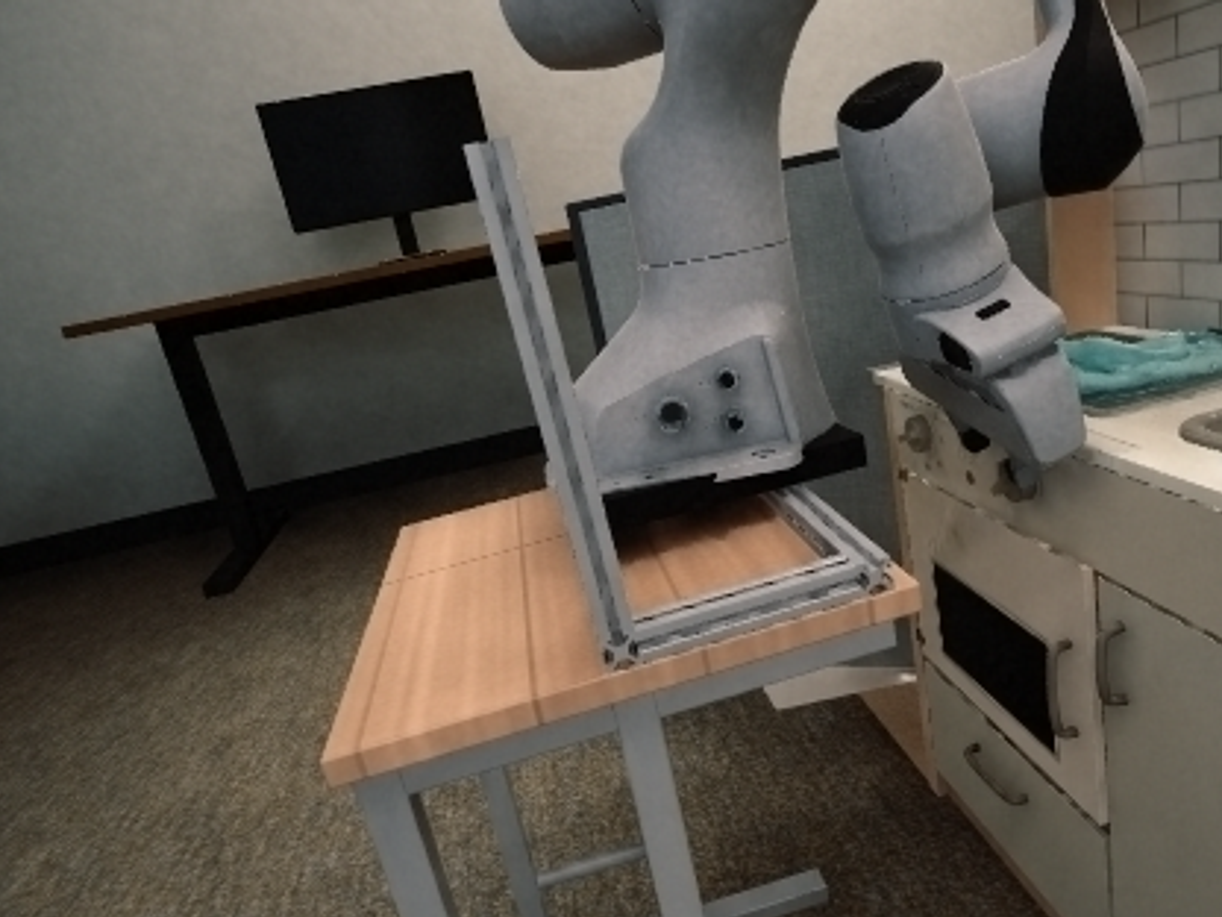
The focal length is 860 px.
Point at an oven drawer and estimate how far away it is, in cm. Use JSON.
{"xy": [1023, 824], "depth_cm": 82.9}
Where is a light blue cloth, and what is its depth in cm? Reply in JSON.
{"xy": [1150, 357], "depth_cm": 72.4}
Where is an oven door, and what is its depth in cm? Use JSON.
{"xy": [1035, 598], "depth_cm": 69.8}
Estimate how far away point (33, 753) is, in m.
1.583
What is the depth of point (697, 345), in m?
0.572
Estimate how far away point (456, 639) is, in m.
0.519
